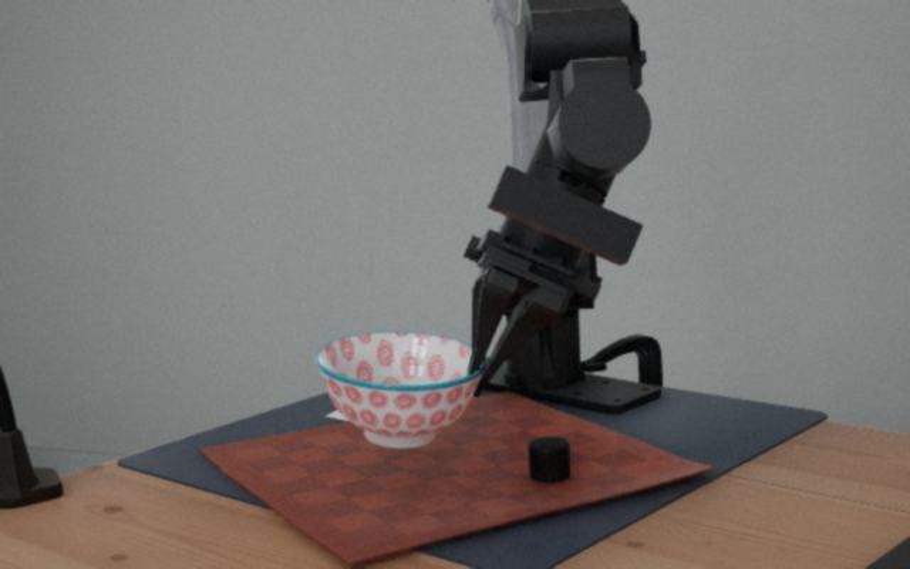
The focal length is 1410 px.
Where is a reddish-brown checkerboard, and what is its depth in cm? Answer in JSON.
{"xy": [475, 457], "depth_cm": 102.8}
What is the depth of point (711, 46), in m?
2.639
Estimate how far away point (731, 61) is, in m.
2.631
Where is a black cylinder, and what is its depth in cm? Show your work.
Pixel: (546, 450)
Edge pixels: (548, 437), (548, 482)
Apparent size = 482 - 437 = 45 px
Actual size ≈ 3.3 cm
Distance from the camera = focal length × actual size / apparent size = 1410 × 3.3 / 45 = 103.4 cm
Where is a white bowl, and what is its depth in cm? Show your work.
Pixel: (388, 370)
Edge pixels: (327, 389), (474, 389)
Apparent size = 474 - 327 = 147 px
Actual size ≈ 10.0 cm
Distance from the camera = focal length × actual size / apparent size = 1410 × 10.0 / 147 = 95.9 cm
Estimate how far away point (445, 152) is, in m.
2.872
